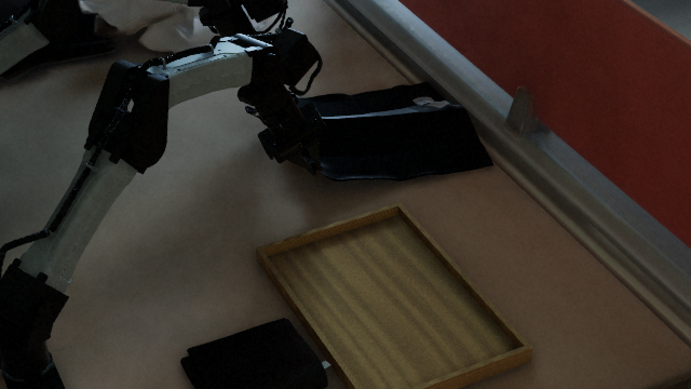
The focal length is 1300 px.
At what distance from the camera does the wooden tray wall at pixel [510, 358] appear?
Around 1.78 metres
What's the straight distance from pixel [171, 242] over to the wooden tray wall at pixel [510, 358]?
Around 0.59 metres
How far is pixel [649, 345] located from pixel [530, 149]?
Around 0.46 metres
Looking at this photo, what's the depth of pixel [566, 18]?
Around 2.01 metres
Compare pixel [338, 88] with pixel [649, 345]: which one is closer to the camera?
Pixel [649, 345]
